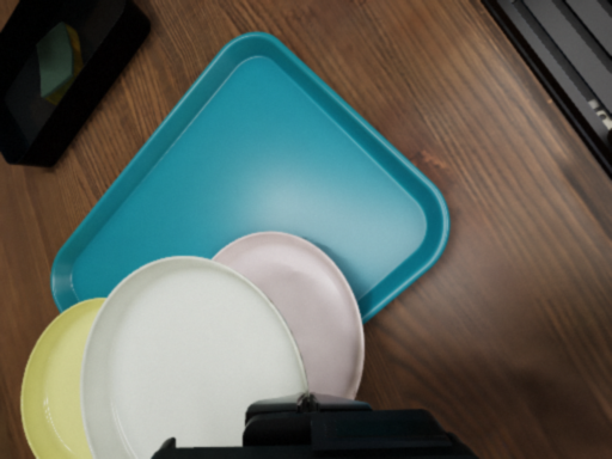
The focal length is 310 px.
Let me know the depth of the point at (367, 287). [metres]
Answer:
Measured from the camera, the point at (367, 287) is 0.273m away.
Camera distance of the point at (96, 68)? [metres]
Answer:
The range from the camera to the point at (96, 68) is 0.377m.
What depth would a depth sensor at the camera report for the point at (456, 450)? [metres]
Answer:
The point at (456, 450) lies at roughly 0.094m from the camera.
